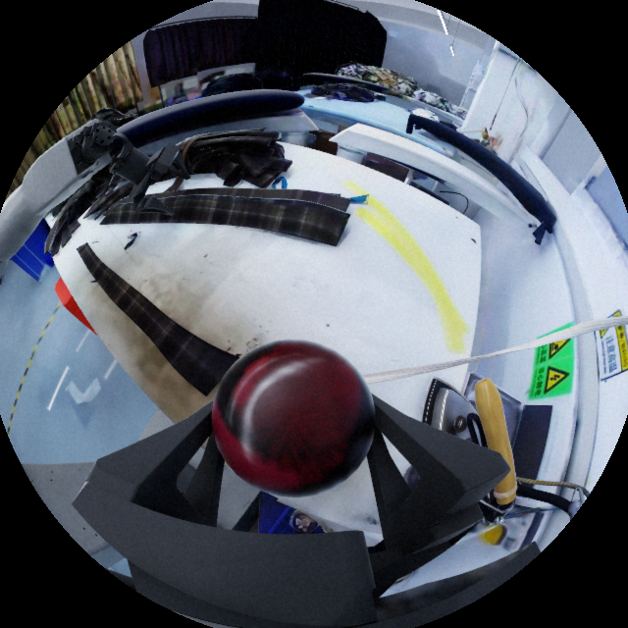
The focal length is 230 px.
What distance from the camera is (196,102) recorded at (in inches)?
17.14

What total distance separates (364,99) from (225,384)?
5.970 ft

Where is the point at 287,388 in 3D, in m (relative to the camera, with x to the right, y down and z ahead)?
(-0.009, 0.026, 0.075)

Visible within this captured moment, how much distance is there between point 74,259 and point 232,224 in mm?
508

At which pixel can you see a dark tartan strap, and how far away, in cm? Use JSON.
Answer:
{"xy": [184, 355], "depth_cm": 30.2}

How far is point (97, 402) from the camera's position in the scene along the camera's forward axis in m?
0.837

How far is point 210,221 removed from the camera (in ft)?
1.365

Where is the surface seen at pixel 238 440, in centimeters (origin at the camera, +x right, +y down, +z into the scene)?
(-2.5, 4.3, 6.6)

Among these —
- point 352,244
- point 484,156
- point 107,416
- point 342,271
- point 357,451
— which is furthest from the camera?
point 107,416

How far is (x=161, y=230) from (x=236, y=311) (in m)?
0.300

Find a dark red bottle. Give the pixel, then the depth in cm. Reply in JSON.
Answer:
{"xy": [310, 443], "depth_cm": 6.7}

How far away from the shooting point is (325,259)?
0.398 metres

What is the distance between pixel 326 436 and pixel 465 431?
304 millimetres

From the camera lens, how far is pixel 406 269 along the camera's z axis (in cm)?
40.5

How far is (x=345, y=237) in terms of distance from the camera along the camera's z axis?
42.5 cm

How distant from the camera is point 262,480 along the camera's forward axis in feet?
0.205

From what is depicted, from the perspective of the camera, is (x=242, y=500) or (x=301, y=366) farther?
(x=242, y=500)

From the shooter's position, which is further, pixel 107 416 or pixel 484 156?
pixel 107 416

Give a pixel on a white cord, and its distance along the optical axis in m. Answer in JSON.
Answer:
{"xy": [528, 345], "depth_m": 0.123}

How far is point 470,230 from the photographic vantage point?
495 millimetres
